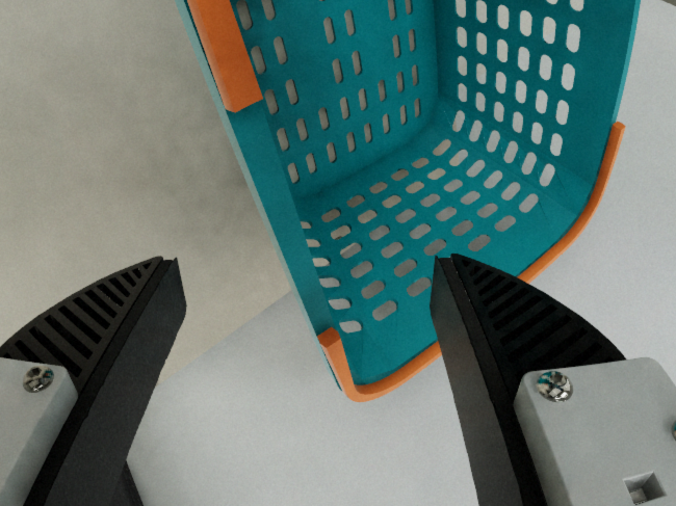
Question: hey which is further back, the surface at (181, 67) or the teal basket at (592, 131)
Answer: the teal basket at (592, 131)

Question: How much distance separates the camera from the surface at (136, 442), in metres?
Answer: 0.369 m

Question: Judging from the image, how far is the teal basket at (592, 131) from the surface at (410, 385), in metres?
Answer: 0.251 m

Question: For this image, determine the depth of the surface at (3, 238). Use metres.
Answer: 0.225 m

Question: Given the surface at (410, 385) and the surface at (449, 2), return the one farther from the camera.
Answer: the surface at (410, 385)

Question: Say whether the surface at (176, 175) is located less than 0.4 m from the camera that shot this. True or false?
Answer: true

